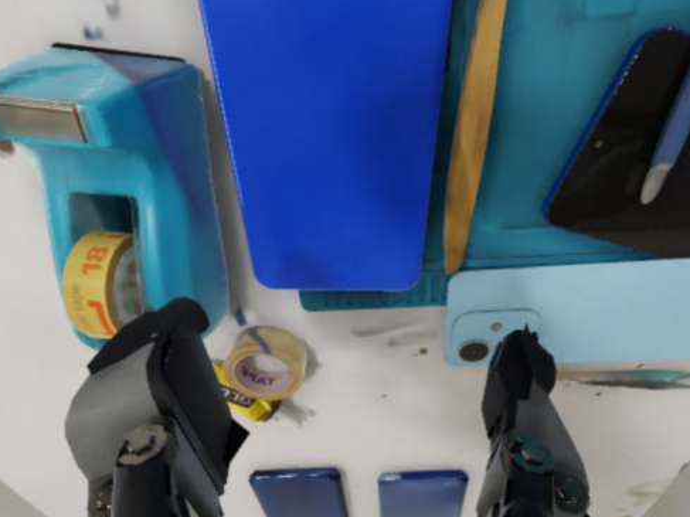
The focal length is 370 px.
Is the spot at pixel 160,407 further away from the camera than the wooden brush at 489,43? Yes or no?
no
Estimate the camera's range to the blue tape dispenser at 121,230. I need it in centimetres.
Roughly 17.0 cm from the viewpoint.
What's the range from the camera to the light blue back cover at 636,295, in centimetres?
About 17.8 cm.
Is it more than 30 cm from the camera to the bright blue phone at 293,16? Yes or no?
no
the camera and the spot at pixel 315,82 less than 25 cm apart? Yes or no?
yes
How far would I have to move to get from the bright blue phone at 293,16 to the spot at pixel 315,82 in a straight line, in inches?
Looks like 0.7 in.
